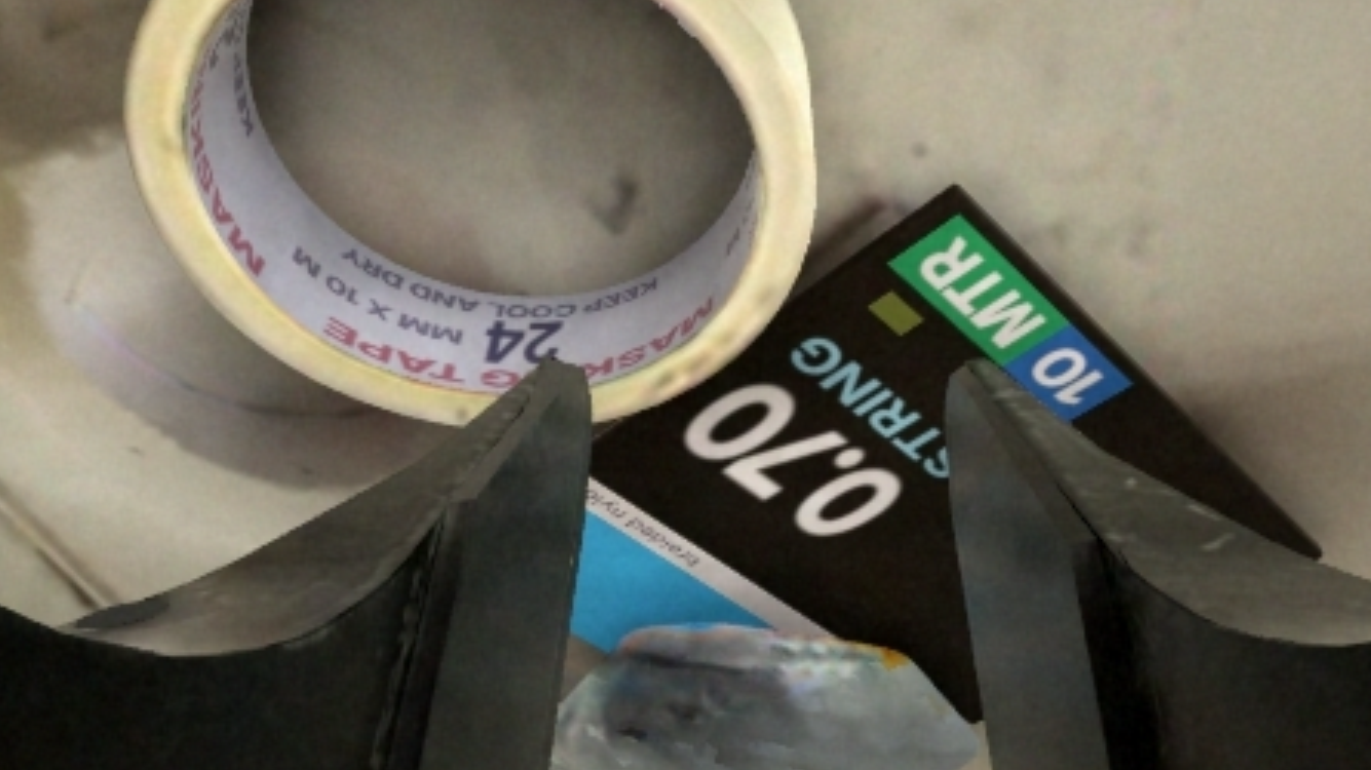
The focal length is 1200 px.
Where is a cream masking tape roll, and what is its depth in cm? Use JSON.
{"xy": [377, 334], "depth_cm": 18.9}
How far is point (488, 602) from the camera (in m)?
0.101
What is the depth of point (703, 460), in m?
0.228
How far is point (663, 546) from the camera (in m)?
0.244
